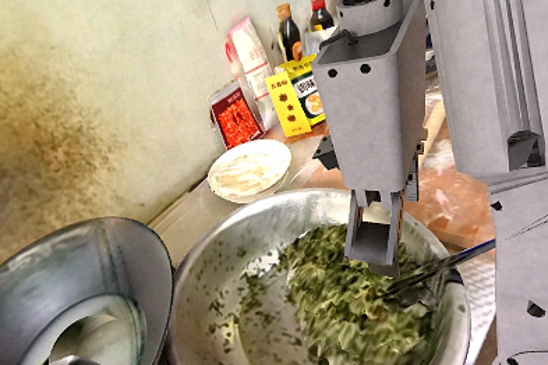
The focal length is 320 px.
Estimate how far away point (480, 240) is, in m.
0.426
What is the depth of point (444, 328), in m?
0.319
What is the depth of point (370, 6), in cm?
16.9
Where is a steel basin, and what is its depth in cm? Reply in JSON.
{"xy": [223, 353], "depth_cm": 42.8}
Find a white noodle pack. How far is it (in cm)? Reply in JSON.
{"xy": [239, 34], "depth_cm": 71.6}
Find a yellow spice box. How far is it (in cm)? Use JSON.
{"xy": [283, 107], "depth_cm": 74.7}
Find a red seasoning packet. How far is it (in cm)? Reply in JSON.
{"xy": [239, 131], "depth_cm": 78.3}
